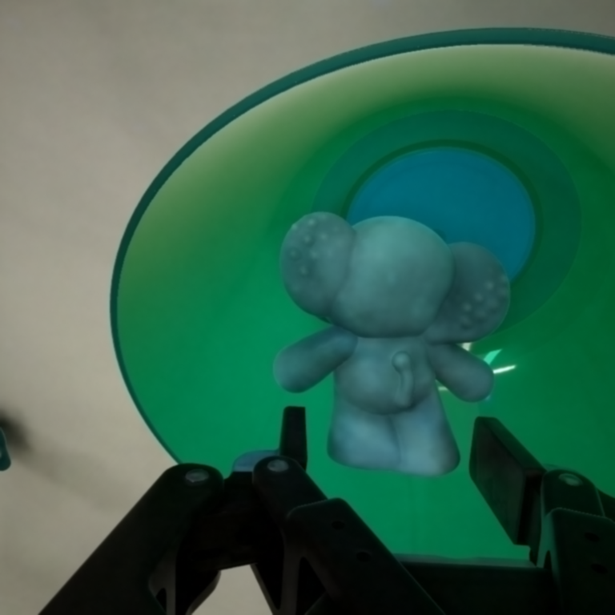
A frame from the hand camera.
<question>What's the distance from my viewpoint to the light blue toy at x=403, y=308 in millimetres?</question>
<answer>The range from the camera to the light blue toy at x=403, y=308 is 146 mm.</answer>
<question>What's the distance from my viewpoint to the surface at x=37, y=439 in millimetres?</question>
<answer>The range from the camera to the surface at x=37, y=439 is 318 mm.</answer>
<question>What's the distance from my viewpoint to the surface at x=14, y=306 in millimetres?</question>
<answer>The range from the camera to the surface at x=14, y=306 is 244 mm.</answer>
